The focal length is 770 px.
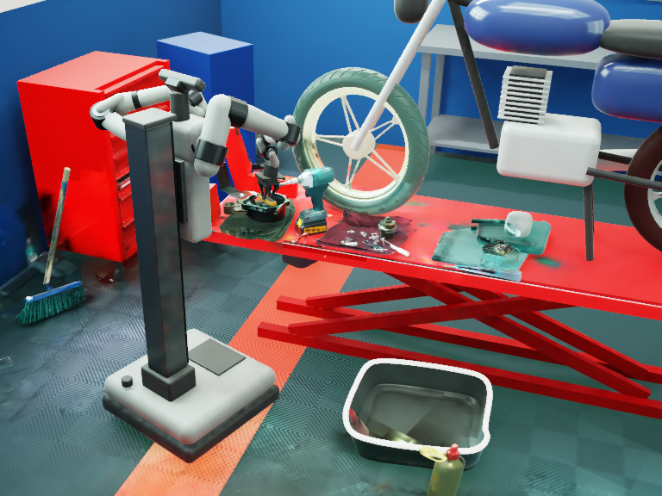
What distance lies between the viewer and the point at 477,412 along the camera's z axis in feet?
9.892

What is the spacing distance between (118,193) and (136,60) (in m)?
0.697

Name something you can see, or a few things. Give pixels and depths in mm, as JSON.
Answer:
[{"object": "yellow liquid bottle", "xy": [449, 471], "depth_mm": 2551}, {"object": "engine cover", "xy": [259, 209], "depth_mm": 2958}, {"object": "maroon shop rag", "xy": [404, 226], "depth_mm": 2988}, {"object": "motorcycle wheel", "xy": [414, 125], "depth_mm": 2825}]

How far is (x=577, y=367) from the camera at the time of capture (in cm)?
311.1

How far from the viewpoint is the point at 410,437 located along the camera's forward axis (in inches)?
114.39

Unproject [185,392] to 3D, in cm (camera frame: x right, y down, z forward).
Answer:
(-52.7, 52.4, 280.3)

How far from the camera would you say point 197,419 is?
2.687 metres

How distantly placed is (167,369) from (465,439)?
1135mm

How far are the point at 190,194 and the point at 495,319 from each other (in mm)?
1361

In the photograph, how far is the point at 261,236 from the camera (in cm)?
290.3

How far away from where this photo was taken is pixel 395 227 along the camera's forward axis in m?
2.898

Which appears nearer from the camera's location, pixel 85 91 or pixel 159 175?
pixel 159 175

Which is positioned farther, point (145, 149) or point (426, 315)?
point (426, 315)

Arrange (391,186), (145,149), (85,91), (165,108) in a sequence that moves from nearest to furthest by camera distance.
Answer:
1. (145,149)
2. (391,186)
3. (85,91)
4. (165,108)

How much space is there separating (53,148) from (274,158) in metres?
1.331

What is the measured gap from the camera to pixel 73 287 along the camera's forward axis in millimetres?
3631

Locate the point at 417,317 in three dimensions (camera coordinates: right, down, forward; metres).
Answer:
(0.357, 0.286, 3.186)

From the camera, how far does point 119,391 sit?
2.831 metres
